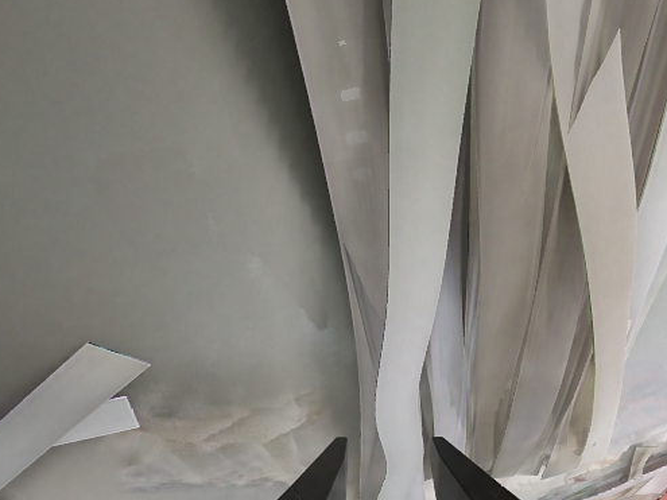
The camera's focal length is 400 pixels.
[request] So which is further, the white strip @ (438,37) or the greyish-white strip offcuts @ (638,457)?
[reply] the greyish-white strip offcuts
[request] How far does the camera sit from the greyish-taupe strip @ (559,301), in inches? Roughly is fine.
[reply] 5 inches
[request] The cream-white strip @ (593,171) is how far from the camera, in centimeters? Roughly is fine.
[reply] 10 centimeters
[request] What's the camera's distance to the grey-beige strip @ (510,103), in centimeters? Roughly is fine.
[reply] 9 centimeters
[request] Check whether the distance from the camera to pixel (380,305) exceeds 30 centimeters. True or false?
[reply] false
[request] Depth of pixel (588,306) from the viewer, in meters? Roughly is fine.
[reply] 0.13 meters
